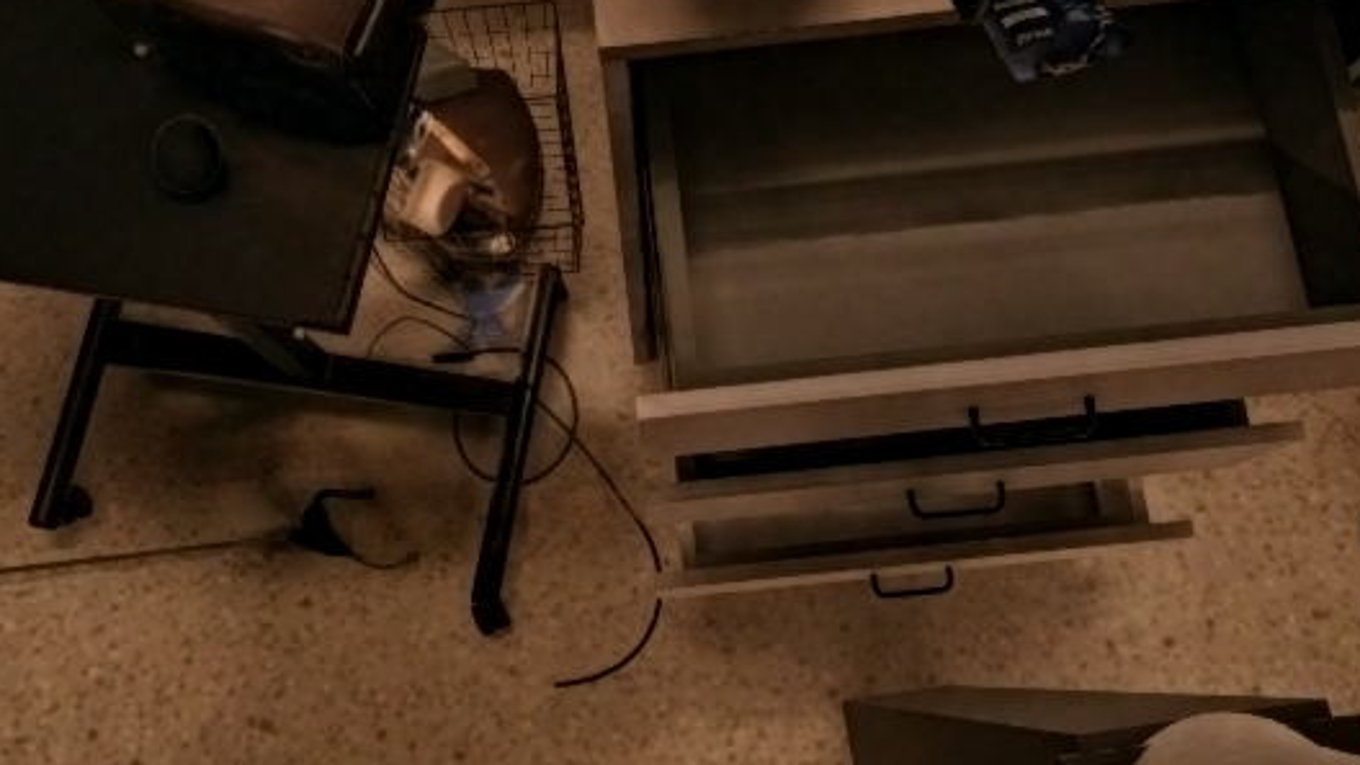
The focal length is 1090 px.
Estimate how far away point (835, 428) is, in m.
0.864
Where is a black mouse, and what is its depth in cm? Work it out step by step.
Position in the image: (186, 153)
Opposite edges: (186, 116), (186, 193)
Apparent span = 193 - 116 = 77 px
Physical span: about 6.7 cm
Depth = focal length * physical span / apparent span = 1090 * 6.7 / 77 = 94.8 cm
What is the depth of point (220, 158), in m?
0.956
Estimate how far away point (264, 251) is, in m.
0.954
